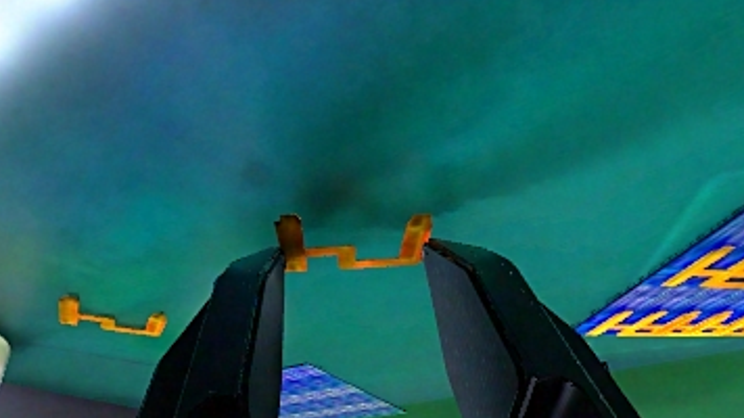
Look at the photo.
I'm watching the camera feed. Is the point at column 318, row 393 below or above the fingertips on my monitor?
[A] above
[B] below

[B] below

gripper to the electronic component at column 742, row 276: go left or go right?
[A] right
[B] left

[A] right

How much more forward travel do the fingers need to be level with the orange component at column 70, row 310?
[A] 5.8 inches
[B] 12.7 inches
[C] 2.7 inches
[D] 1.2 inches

[D] 1.2 inches

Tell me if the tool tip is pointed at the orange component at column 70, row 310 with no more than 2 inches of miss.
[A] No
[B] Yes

[A] No

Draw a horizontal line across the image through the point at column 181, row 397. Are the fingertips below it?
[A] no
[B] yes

[A] no

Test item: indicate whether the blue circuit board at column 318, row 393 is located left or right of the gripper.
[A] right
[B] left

[B] left

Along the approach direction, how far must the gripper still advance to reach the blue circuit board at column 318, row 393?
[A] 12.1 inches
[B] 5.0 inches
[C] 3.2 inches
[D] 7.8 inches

[C] 3.2 inches

